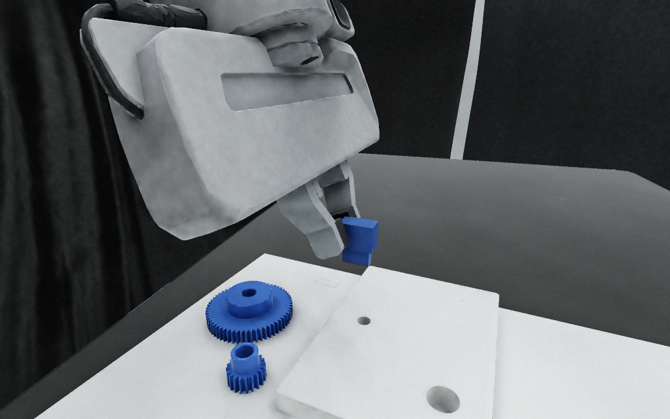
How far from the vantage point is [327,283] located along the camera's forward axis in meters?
0.319

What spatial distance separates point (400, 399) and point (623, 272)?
0.299 m

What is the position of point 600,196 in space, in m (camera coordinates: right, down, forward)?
(0.421, -0.021, 0.582)

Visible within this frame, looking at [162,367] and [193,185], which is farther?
[162,367]

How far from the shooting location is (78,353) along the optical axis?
0.818ft

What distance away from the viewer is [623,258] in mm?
381

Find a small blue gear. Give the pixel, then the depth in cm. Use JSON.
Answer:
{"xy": [243, 372], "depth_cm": 20.7}

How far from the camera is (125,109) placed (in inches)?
4.94

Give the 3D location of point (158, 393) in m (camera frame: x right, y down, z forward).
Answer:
(-0.100, 0.104, 0.208)

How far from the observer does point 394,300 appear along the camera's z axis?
0.890 ft

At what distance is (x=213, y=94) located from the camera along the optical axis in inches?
5.41

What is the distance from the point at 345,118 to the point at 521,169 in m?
0.632

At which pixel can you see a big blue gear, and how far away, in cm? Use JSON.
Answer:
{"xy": [242, 308], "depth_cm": 25.4}

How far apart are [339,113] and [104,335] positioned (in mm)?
231

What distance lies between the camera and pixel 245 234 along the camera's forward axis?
17.19 inches

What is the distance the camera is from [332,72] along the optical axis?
0.242 m

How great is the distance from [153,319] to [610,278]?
0.403 m

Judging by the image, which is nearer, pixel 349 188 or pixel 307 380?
pixel 307 380

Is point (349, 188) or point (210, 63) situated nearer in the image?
point (210, 63)
